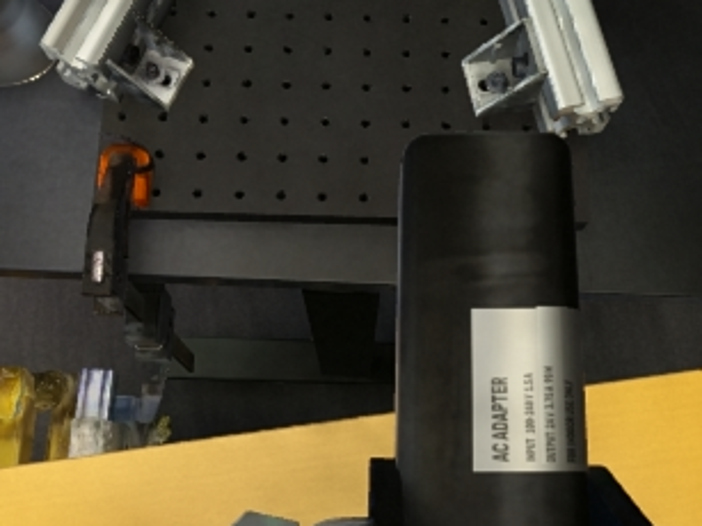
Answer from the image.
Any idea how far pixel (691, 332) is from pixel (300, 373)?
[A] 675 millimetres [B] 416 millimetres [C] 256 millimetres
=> A
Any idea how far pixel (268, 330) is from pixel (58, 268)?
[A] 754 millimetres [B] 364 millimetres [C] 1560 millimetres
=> A
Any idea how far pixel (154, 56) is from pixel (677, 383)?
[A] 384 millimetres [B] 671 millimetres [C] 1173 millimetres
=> A
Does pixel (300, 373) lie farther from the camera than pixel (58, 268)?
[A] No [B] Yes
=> B
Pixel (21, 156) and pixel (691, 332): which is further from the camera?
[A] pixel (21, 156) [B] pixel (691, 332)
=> B
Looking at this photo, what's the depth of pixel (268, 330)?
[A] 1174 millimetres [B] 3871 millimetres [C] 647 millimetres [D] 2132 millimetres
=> A
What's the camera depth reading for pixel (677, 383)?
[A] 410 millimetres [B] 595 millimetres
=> A
